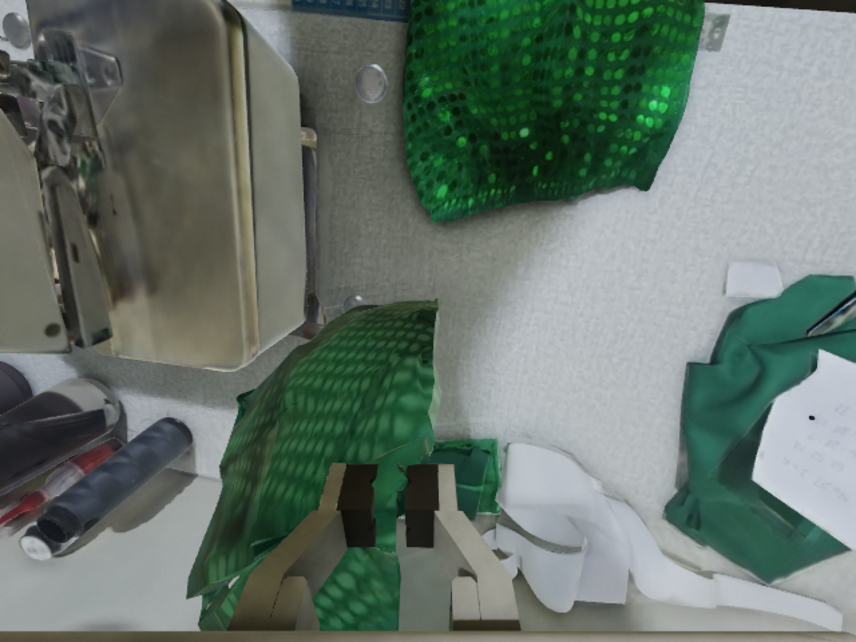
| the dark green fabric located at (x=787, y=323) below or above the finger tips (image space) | Above |
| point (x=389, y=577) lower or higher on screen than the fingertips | Lower |
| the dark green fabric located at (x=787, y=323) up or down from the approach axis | Down |
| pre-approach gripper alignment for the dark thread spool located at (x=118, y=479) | 28.1 cm to the left, 19.4 cm down |
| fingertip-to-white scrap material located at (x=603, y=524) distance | 31.9 cm |
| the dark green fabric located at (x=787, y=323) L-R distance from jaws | 29.5 cm to the right |
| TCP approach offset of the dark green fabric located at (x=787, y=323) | 17.1 cm |
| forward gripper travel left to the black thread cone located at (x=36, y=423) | 17.9 cm |
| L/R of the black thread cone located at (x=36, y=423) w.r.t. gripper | Left |
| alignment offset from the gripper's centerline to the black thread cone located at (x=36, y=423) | 36.5 cm to the left, 15.3 cm down |
